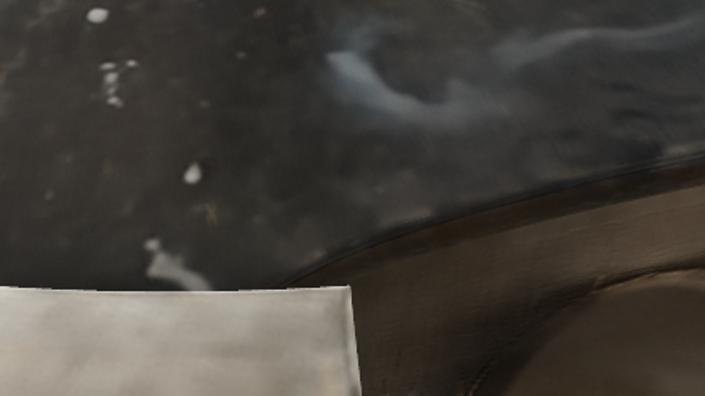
How far apart are the point at (x=37, y=348) and the point at (x=432, y=297) in real space, point to point? Reply in plain English. The vector from the point at (x=37, y=348) to the point at (x=432, y=297) has a length of 161mm.
How far apart are the point at (x=549, y=321) and the point at (x=160, y=386) in real space, point to point? Reply in plain English. The vector from the point at (x=549, y=321) to the point at (x=160, y=386) has a length of 217mm.
How far apart are the point at (x=405, y=310) and the point at (x=594, y=333) in real space, point to point? Reply in plain English. The vector from the point at (x=405, y=310) to the point at (x=594, y=333) has a length of 113mm.
Camera-to-point at (x=432, y=297) range? Reply in plain English. Relative to the camera, the point at (x=432, y=297) sits at a depth of 261mm.
Compute the depth of the point at (x=279, y=360) in camera coordinates. Reply in plain English. The scene depth at the point at (x=279, y=360) is 137mm.
Tell me the distance from the viewpoint to the point at (x=160, y=386). Reply in plain English. The z-distance from the camera to the point at (x=160, y=386) is 129mm.
From where this photo was taken, how far away is the point at (x=37, y=348)? Reply in plain English. The distance between the lens and the point at (x=37, y=348) is 127mm.
How far is the point at (x=405, y=310) from me, looking through this camera? Reply in plain English. From the lens, the point at (x=405, y=310) is about 261mm away.
